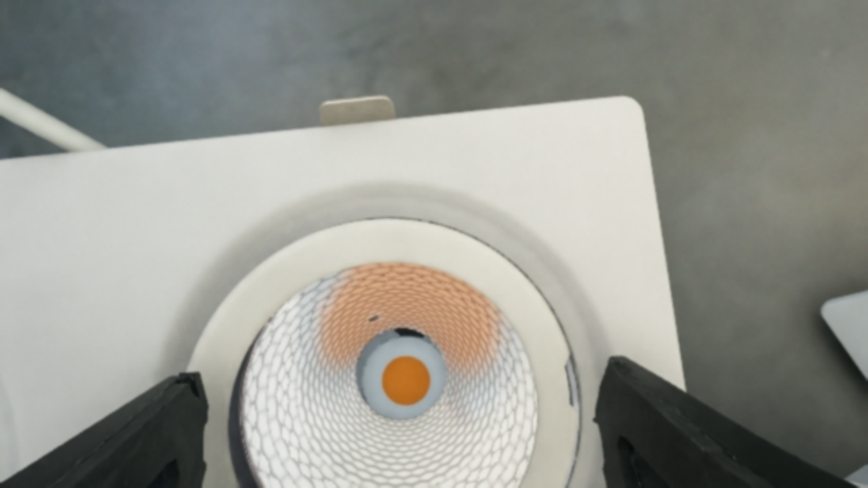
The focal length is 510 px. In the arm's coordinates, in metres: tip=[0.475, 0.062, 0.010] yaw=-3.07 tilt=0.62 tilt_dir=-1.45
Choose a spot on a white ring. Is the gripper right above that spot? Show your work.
White ring: pixel (216, 349)
Spot straight below the gripper: (414, 349)
Gap right in the image ≈ -0.039 m
Gap up in the image ≈ 0.008 m
Image right, in the arm's axes = (cos(yaw), sin(yaw)) = (cos(-3.07), sin(-3.07)) = (-0.997, -0.072)
Image up, in the arm's axes = (-sin(yaw), cos(yaw)) = (0.072, -0.997)
Move = gap right · image right + gap up · image up = -0.039 · (-0.997, -0.072) + 0.008 · (0.072, -0.997) = (0.039, -0.005) m
Target = tip + move = (0.475, 0.062) + (0.039, -0.005) = (0.514, 0.057) m
Distance to move = √(0.039² + (-0.005)²) = 0.039 m
Lined up (within 0.02 m)? 0.039 ≥ 0.02, so no
